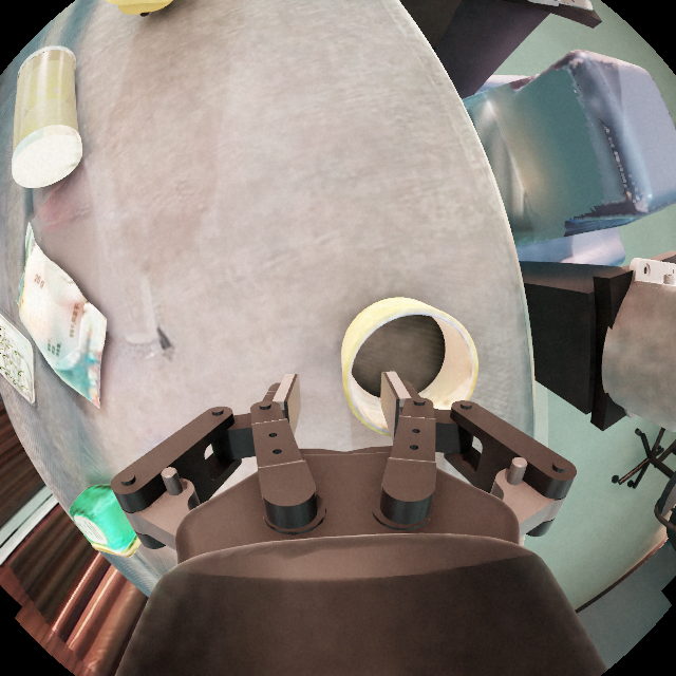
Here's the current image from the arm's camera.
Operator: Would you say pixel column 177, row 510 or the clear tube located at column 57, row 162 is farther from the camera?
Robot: The clear tube located at column 57, row 162 is further away.
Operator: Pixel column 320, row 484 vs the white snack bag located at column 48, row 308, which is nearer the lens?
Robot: Pixel column 320, row 484 is the nearer one.
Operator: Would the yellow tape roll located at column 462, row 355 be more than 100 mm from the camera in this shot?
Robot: yes
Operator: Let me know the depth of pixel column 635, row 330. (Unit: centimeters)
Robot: Roughly 17.0 cm.
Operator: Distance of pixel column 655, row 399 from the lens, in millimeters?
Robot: Somewhere near 148 mm.
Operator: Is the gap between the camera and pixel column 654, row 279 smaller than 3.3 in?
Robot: no
